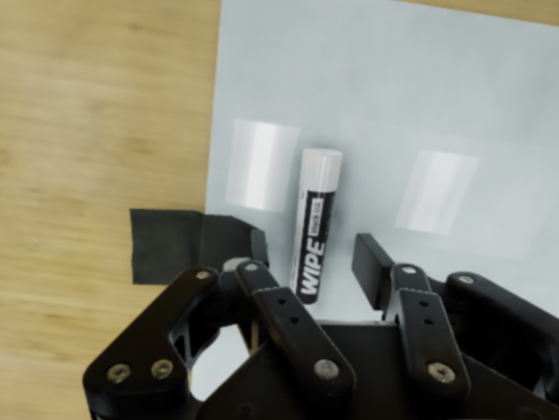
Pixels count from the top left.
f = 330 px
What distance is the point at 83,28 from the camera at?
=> ~14.8 centimetres
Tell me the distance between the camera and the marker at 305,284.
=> ~17.4 centimetres
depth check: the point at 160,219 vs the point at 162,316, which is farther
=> the point at 160,219
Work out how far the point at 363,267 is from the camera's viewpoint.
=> ~15.7 centimetres
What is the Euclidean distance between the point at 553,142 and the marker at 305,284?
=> ~14.0 centimetres
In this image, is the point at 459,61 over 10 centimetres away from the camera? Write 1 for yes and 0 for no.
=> 1
